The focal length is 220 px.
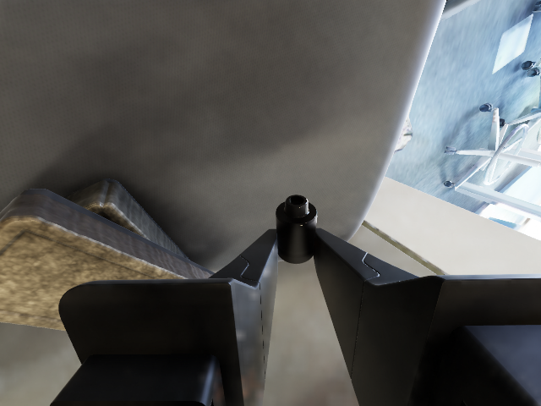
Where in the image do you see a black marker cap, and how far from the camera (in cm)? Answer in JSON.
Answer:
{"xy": [298, 226], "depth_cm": 8.8}

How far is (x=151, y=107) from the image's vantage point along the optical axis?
0.131m

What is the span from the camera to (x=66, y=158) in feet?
0.406

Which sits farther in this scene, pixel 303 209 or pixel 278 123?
pixel 278 123

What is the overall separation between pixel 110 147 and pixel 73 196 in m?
0.034

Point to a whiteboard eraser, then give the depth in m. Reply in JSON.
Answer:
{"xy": [125, 211], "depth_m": 0.124}

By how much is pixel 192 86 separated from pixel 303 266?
28.8 cm

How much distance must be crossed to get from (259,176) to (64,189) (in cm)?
12.5

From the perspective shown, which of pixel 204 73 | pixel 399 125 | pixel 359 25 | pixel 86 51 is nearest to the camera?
pixel 86 51

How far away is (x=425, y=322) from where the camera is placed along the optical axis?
0.037m

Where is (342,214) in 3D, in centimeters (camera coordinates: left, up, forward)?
(-8.0, -1.3, 24.5)

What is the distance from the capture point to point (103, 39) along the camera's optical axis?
0.362 feet

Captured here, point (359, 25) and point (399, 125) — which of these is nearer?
point (359, 25)

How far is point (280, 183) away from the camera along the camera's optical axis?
194 millimetres

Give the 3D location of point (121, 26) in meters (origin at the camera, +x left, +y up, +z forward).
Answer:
(0.075, 0.089, 0.111)

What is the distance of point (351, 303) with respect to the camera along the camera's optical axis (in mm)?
64

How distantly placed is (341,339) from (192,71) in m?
0.155

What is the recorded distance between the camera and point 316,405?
0.739ft

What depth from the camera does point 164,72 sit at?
127 millimetres
